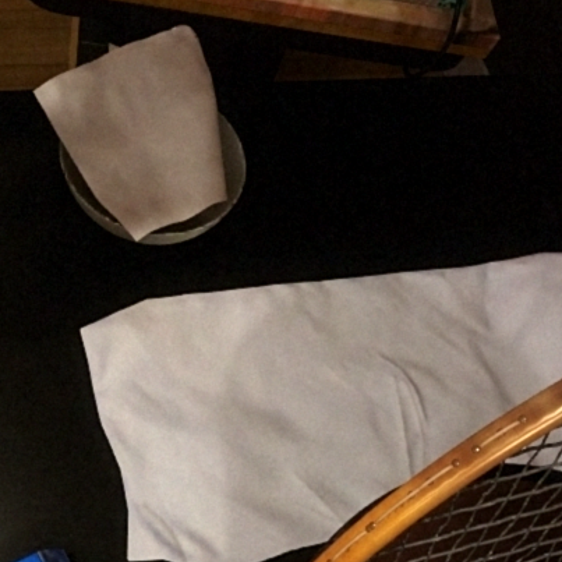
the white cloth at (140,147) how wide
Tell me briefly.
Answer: Just about 0.14 meters.
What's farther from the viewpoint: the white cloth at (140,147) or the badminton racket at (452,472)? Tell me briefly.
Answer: the white cloth
